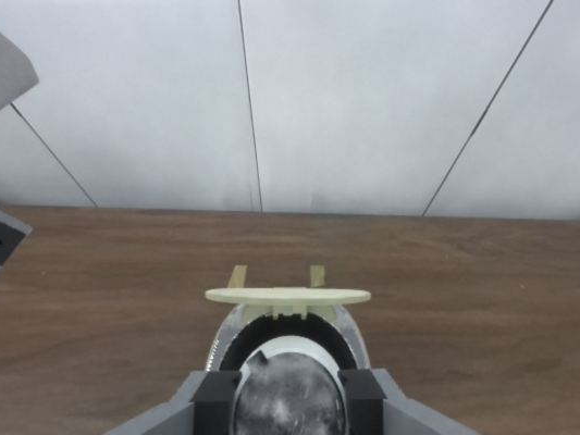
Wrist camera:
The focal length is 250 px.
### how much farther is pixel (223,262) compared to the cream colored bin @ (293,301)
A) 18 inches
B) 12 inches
B) 12 inches

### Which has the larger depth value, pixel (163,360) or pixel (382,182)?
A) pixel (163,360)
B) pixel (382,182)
B) pixel (382,182)

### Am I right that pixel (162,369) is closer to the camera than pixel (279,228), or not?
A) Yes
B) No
A) Yes

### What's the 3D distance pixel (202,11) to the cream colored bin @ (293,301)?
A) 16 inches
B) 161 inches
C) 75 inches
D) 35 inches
A) 16 inches

